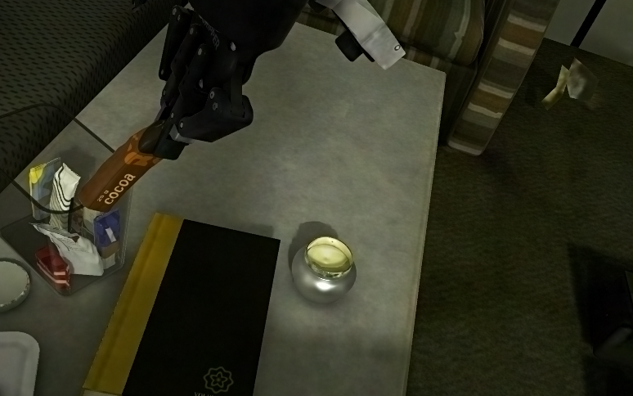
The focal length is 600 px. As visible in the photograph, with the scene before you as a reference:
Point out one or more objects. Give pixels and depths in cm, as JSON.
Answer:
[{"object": "silver jar", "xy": [316, 265], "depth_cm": 73.5}, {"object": "brown wrapper", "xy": [140, 154], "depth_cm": 47.8}, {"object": "round disc", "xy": [10, 285], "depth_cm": 66.1}, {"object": "white wrapper", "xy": [62, 191], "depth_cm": 69.7}]

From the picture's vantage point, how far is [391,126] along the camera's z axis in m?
1.084

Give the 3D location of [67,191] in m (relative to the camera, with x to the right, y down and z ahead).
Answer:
(-0.285, -0.007, 0.694)

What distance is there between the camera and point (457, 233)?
159.6cm

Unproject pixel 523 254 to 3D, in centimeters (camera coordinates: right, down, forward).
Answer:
(56.3, 15.2, 159.7)

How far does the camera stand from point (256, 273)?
2.308 feet

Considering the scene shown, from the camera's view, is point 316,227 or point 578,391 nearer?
point 316,227

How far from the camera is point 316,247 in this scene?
0.757 m

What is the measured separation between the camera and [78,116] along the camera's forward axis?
908 millimetres

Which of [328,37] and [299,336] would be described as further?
[328,37]

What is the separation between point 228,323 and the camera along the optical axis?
2.114 ft

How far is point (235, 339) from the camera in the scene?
24.88 inches

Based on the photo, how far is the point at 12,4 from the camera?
3.884 feet

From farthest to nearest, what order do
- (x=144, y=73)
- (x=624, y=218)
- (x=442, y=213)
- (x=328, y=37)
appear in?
(x=624, y=218), (x=442, y=213), (x=328, y=37), (x=144, y=73)

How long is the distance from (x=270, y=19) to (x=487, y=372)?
1095 millimetres

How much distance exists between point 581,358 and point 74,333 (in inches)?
45.97

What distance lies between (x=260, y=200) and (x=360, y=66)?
0.472m

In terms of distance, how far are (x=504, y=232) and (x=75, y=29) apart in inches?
46.07
